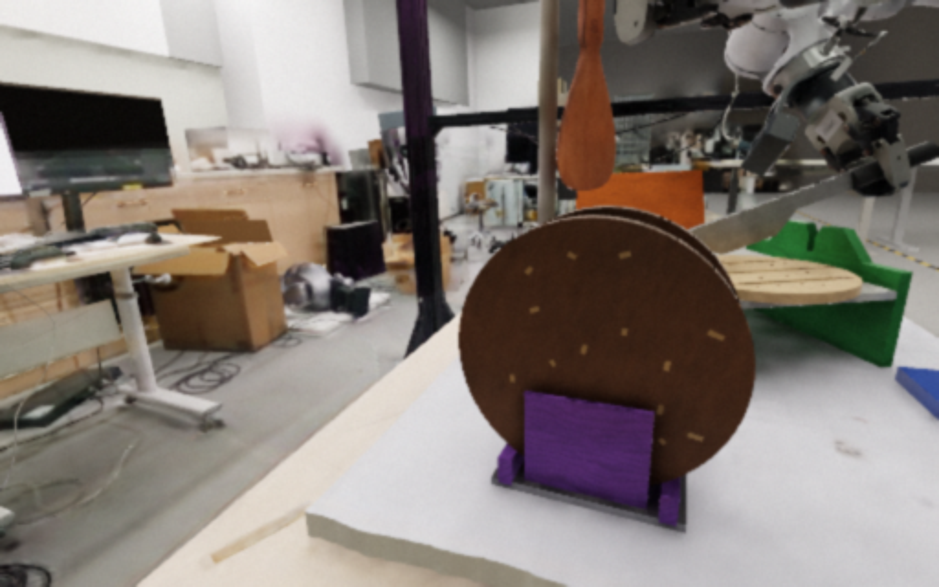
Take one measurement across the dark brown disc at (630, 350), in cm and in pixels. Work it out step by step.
True span ≈ 16.7 cm
Edge pixels: (462, 311), (755, 379)
Span in pixels = √((755 - 462)² + (379 - 311)²) = 301 px
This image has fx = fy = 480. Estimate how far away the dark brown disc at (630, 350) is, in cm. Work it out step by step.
Depth = focal length × true span / span in pixels = 480 × 16.7 / 301 = 26.6 cm
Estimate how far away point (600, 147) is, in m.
0.471
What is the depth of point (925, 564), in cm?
24.9
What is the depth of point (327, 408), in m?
1.737
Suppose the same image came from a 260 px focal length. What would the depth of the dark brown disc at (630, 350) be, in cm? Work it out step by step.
Depth = focal length × true span / span in pixels = 260 × 16.7 / 301 = 14.4 cm
